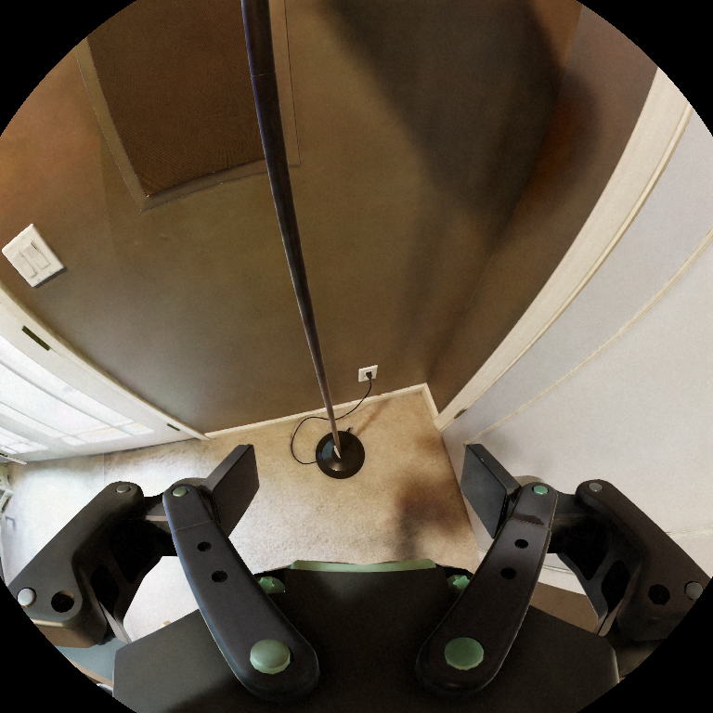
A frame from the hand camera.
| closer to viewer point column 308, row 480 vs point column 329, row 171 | point column 329, row 171 |
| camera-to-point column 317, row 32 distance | 18 centimetres |
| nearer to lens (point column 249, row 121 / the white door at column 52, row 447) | point column 249, row 121 |
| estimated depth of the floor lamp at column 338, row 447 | 105 centimetres |
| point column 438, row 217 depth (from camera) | 51 centimetres |
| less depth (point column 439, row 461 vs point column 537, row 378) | point column 537, row 378 |
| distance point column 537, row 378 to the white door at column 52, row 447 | 225 centimetres |
